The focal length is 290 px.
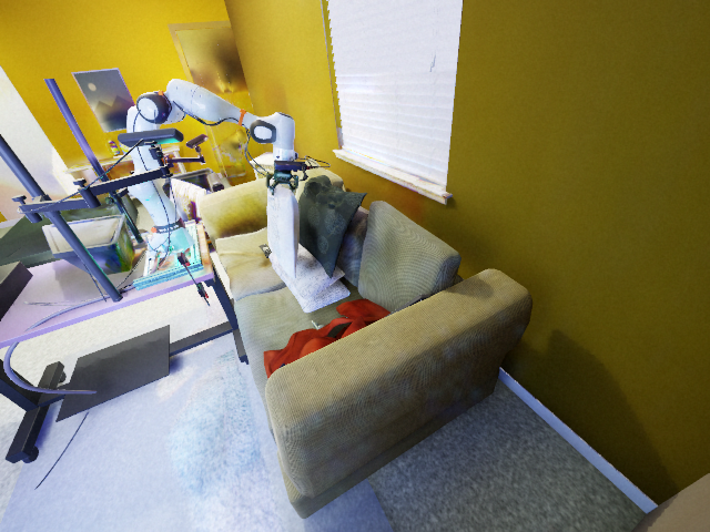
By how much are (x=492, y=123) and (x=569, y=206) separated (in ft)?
1.330

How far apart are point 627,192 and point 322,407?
0.998 metres

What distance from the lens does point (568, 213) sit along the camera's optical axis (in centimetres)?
93.8

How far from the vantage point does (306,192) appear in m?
1.522

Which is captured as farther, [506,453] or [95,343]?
[95,343]

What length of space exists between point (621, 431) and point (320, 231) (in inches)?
55.65

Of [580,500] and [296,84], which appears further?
[296,84]

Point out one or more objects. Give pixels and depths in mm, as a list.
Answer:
- white pillow (282, 212): 1248 mm
- cushion (391, 265): 1213 mm
- dark pillow (320, 225): 1434 mm

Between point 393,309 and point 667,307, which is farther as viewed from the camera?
point 393,309

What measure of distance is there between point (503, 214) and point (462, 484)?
109.9cm

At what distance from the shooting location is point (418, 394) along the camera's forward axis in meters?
0.903

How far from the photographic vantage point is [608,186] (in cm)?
81.8

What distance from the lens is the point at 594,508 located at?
1.075 metres

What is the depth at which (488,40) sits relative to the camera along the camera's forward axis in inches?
38.35

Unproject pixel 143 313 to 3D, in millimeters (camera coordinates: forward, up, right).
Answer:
(2229, -362, -1622)

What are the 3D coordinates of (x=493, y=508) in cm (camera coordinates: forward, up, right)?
(110.1, -91.9, 52.4)

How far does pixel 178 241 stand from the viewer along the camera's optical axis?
140.7 cm

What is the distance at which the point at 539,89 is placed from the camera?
0.888 meters
